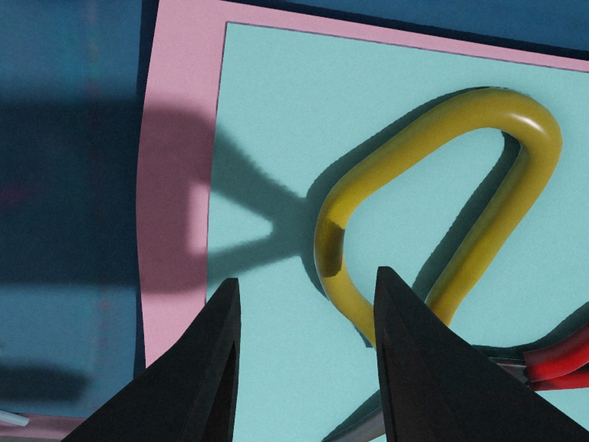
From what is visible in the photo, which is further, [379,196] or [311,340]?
[311,340]

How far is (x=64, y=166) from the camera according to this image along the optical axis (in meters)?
0.146

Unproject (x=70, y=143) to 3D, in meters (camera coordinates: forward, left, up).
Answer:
(0.140, 0.052, 0.018)

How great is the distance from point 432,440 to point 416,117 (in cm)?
6.6

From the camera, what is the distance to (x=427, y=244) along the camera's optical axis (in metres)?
0.160

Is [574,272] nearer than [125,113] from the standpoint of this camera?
No

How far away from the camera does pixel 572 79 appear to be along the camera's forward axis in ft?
0.389

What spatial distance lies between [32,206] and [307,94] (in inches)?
3.18

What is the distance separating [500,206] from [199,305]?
93 millimetres

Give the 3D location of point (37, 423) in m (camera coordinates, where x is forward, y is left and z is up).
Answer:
(0.254, 0.108, -0.085)

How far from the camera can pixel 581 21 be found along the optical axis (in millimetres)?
117

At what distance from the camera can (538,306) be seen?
181mm

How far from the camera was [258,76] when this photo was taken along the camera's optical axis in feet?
0.394

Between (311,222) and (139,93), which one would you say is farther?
(311,222)

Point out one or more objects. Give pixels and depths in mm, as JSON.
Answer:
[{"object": "scissors", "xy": [532, 180], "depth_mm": 131}, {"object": "pink paper sheet", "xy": [171, 97], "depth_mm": 126}]

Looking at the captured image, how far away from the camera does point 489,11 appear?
11.5 cm

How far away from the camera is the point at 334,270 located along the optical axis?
0.155 meters

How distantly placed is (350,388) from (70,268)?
0.107m
